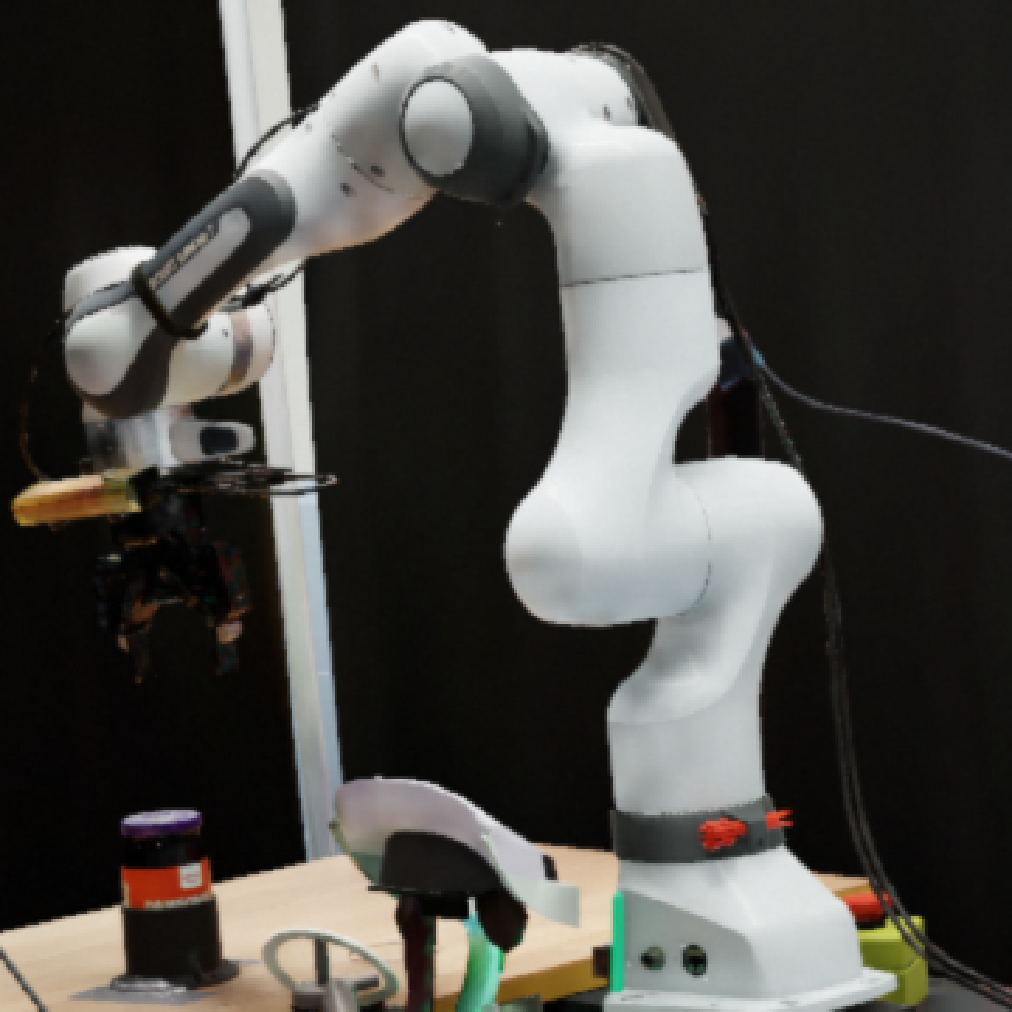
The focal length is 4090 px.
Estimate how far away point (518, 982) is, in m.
3.318
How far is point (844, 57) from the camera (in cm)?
372.4
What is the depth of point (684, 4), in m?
3.792
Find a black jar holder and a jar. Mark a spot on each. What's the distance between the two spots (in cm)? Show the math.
Black jar holder: at (198, 959), depth ≈ 336.5 cm
Jar: at (158, 872), depth ≈ 335.4 cm
Offset across the image ≈ 7.9 cm
Depth offset = 336.5 − 335.4 = 1.1 cm
Distance = √(offset across the image² + depth offset²) = √(7.9² + 1.1²) = 8.0 cm
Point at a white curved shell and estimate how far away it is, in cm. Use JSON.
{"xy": [397, 833], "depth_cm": 294.7}
